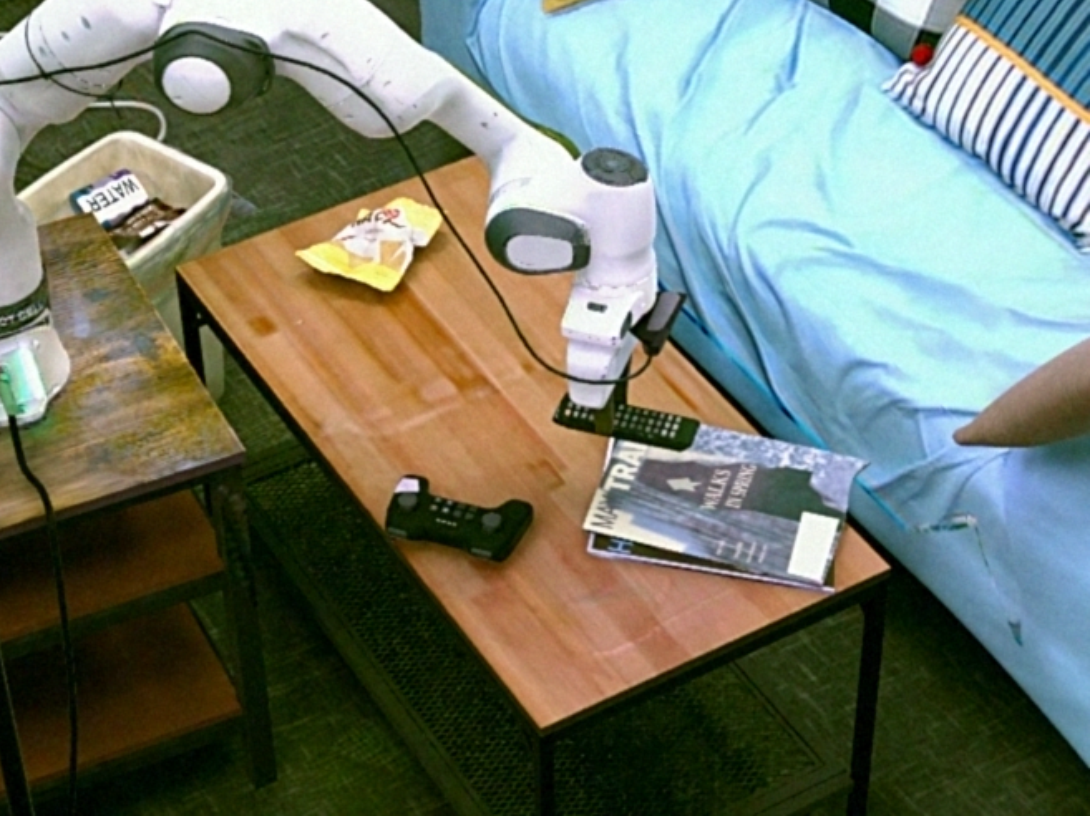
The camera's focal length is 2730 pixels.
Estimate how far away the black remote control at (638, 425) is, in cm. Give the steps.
Physical size ≈ 16.0 cm
Edges: (557, 408), (694, 437)
Size in the image = √((694 - 557)² + (437 - 408)²) = 140 px
Depth = focal length × physical size / size in the image = 2730 × 16.0 / 140 = 312.0 cm
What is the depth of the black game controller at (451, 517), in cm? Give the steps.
Physical size ≈ 15.5 cm
Edges: (389, 502), (524, 535)
Size in the image = √((524 - 389)² + (535 - 502)²) = 139 px
Depth = focal length × physical size / size in the image = 2730 × 15.5 / 139 = 304.4 cm
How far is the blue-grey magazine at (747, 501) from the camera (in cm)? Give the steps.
Physical size ≈ 27.9 cm
Edges: (605, 469), (844, 524)
Size in the image = √((844 - 605)² + (524 - 469)²) = 245 px
Depth = focal length × physical size / size in the image = 2730 × 27.9 / 245 = 310.9 cm
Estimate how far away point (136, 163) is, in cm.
383.8
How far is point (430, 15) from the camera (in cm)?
410.0
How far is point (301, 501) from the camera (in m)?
3.802
